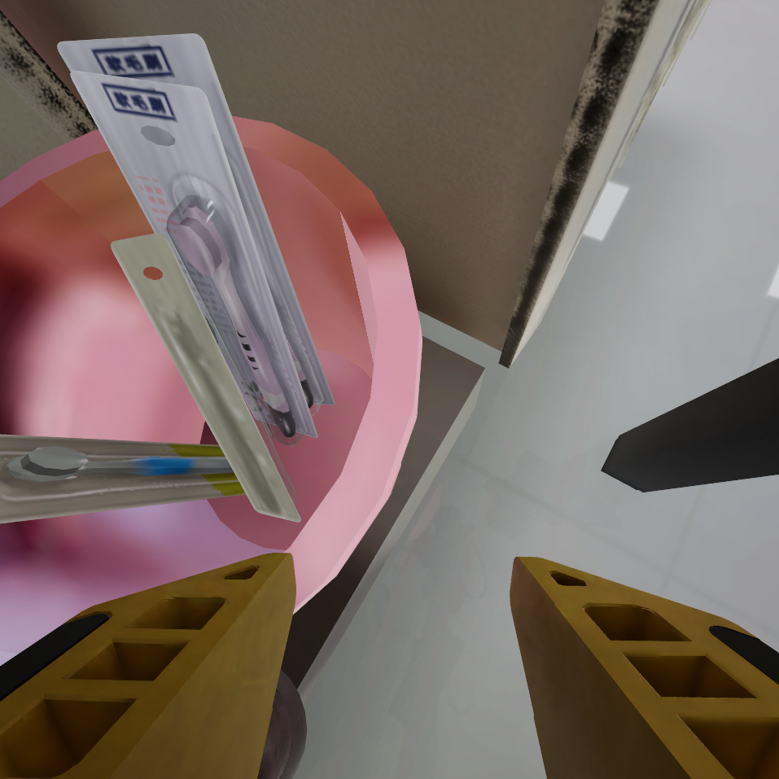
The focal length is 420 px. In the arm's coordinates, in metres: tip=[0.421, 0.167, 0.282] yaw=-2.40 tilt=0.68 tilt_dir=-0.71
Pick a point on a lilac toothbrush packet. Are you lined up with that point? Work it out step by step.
Lilac toothbrush packet: pixel (242, 294)
Where the gripper would land, going straight down: (436, 529)
Error right in the image ~ -0.081 m
Error up in the image ~ 0.113 m
Image right, in the arm's axes = (cos(yaw), sin(yaw)) = (cos(-2.40), sin(-2.40)) = (-0.737, -0.675)
Image up, in the arm's axes = (-sin(yaw), cos(yaw)) = (0.675, -0.737)
Move = error right * image right + error up * image up = -0.081 * (-0.737, -0.675) + 0.113 * (0.675, -0.737) = (0.136, -0.029) m
Goal = tip + move = (0.421, 0.167) + (0.136, -0.029) = (0.557, 0.138) m
Length of the move = sqrt(0.136**2 + (-0.029)**2) = 0.139 m
Lined up (within 0.02 m)? 0.139 >= 0.02, so no
